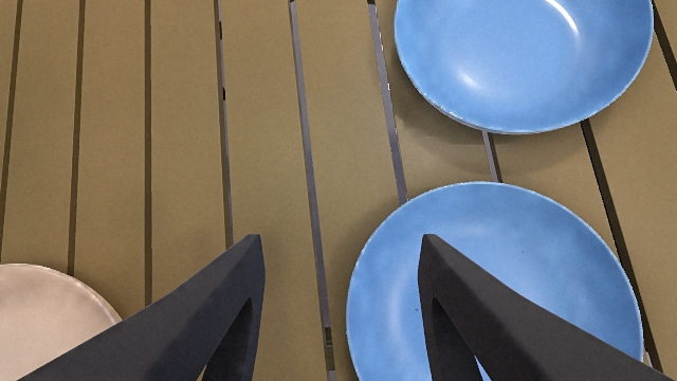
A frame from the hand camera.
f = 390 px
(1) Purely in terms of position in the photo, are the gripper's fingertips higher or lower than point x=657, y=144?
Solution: Lower
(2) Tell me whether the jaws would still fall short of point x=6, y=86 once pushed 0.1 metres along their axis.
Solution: Yes
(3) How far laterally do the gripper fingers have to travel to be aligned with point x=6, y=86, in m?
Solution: left 0.254
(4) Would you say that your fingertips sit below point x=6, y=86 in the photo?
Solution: Yes
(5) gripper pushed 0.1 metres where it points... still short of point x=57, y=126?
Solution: Yes
